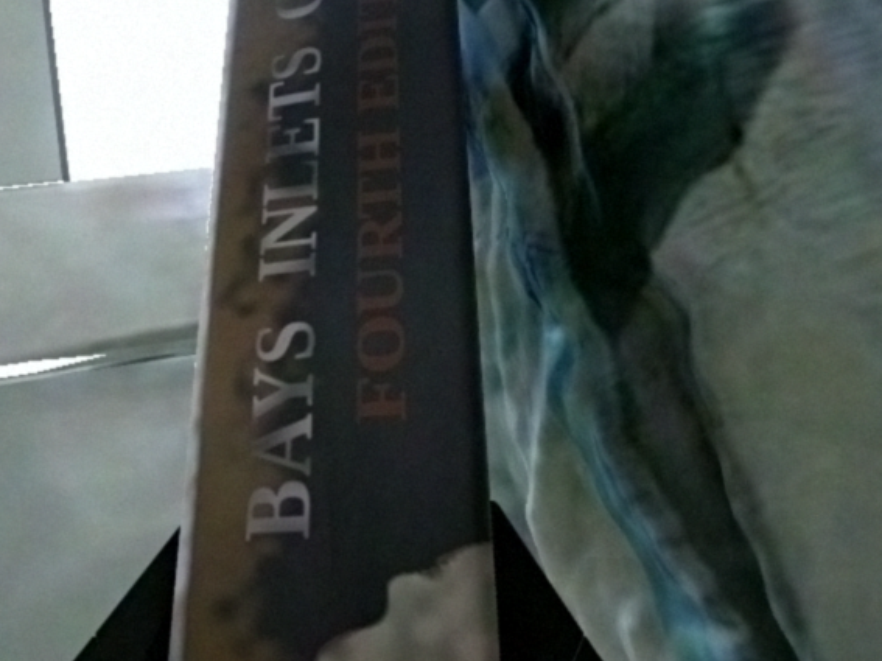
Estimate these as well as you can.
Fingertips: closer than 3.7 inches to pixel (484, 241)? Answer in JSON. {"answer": false}
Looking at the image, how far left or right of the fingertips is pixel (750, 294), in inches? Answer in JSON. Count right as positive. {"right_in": 4.0}
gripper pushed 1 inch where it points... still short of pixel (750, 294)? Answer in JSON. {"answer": true}
